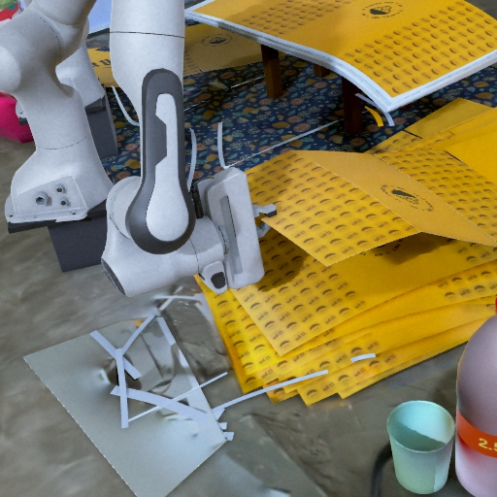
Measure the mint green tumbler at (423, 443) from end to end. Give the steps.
Physical size ≈ 13.2 cm
Endpoints: (416, 400), (433, 493)
Apparent size = √((433 - 416)² + (493 - 400)²) = 95 px
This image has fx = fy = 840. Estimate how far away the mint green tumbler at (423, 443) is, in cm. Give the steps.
Distance = focal length · physical size / apparent size = 840 · 13.2 / 95 = 116.7 cm
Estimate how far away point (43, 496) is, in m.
1.278
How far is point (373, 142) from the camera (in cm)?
202.5
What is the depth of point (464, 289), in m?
1.467
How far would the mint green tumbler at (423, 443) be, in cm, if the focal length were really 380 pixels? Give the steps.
Distance = focal length · physical size / apparent size = 380 · 13.2 / 95 = 52.8 cm
